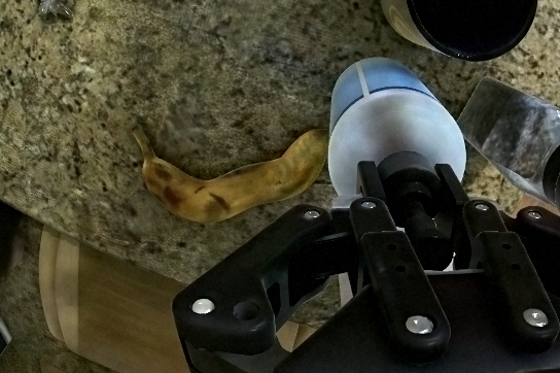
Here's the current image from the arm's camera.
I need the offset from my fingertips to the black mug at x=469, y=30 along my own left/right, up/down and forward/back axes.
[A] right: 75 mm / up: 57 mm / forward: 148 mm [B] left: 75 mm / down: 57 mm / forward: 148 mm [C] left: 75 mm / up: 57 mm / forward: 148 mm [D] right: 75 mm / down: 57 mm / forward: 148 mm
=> [A] right: 75 mm / up: 57 mm / forward: 148 mm
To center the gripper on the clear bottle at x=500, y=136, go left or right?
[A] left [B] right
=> [B] right
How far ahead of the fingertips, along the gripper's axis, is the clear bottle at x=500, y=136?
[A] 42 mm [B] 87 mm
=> [B] 87 mm
